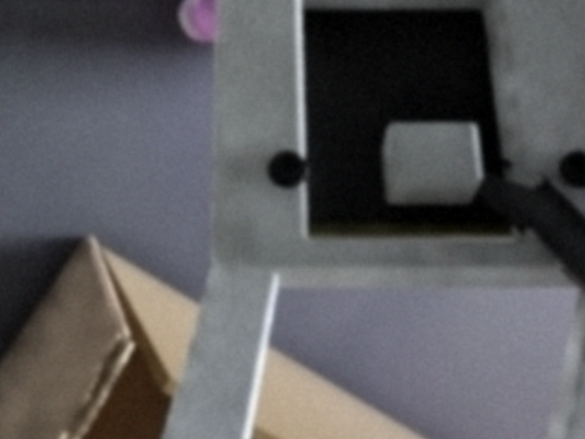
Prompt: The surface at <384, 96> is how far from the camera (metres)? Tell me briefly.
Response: About 0.113 metres.

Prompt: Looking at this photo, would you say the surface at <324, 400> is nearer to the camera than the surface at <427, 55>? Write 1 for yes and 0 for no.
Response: 0

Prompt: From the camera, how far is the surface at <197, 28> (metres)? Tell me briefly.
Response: The surface at <197, 28> sits about 0.234 metres away.

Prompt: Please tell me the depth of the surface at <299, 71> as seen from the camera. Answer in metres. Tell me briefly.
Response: Looks like 0.107 metres.

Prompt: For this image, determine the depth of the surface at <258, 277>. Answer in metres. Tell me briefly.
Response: I'd say 0.100 metres.

